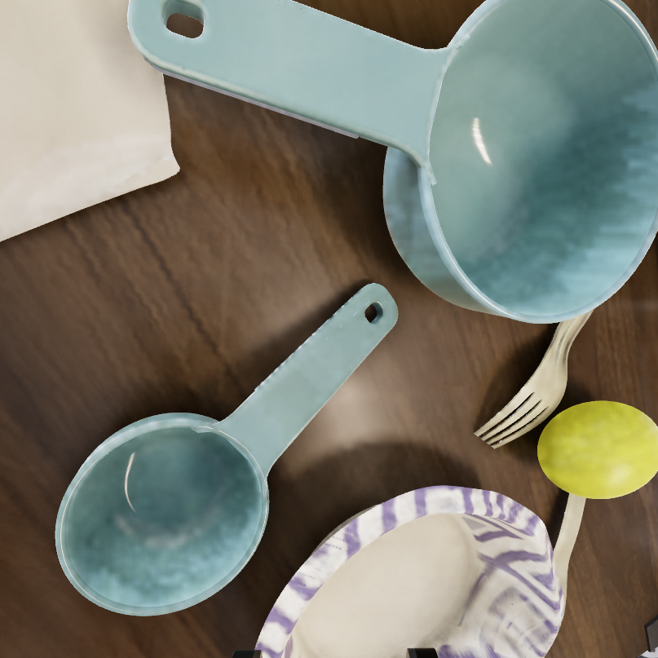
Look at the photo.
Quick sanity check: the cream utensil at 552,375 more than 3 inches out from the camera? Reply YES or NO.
YES
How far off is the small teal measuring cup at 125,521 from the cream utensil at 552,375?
~7.6 inches
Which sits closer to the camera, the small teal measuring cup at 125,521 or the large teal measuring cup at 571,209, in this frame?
the small teal measuring cup
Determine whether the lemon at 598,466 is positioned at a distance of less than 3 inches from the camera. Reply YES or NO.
NO
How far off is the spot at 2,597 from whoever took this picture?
~5.0 inches
